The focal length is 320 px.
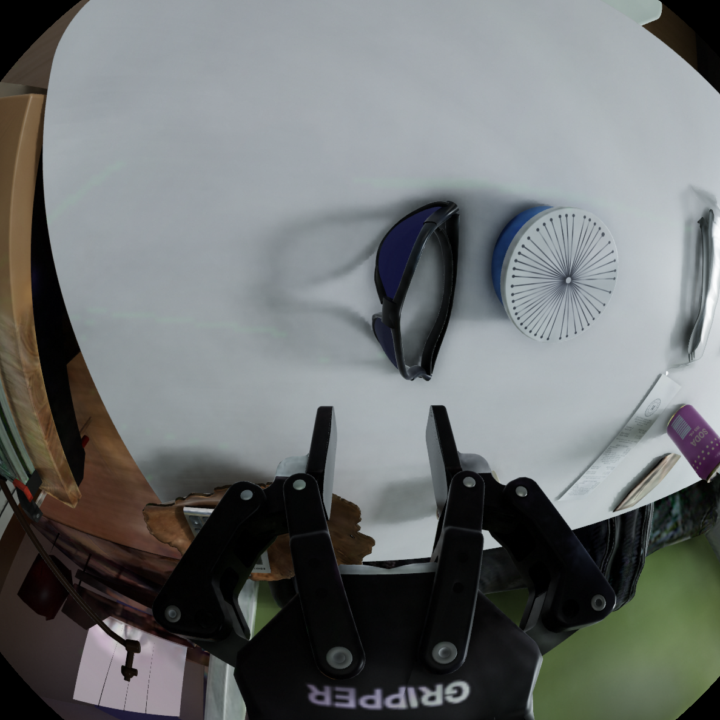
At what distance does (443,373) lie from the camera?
268mm

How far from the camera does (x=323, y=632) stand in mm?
57

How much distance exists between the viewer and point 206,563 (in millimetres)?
74

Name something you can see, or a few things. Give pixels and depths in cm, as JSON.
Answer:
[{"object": "dark sunglasses", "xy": [389, 277], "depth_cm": 19.5}, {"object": "white paper receipt", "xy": [594, 479], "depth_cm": 38.8}, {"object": "round container", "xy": [540, 291], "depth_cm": 19.3}, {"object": "purple soda can", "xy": [688, 424], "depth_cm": 29.2}]

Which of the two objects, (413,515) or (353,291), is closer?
(353,291)

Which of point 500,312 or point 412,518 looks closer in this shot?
point 500,312

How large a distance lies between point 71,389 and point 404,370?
5.788 feet

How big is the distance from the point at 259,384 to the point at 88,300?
0.18m

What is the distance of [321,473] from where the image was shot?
0.11 metres

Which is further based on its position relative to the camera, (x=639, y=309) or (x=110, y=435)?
(x=110, y=435)

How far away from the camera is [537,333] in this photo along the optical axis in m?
0.21

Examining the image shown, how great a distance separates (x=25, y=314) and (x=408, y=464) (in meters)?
0.46

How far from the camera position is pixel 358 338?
0.809ft

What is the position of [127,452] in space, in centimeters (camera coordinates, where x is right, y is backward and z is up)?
(-127.8, -139.0, -49.6)

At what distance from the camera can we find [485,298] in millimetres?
231

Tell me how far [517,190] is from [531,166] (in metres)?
0.02

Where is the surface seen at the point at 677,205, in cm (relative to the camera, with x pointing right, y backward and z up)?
(30.2, -17.4, 15.2)

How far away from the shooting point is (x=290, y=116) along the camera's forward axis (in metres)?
0.16
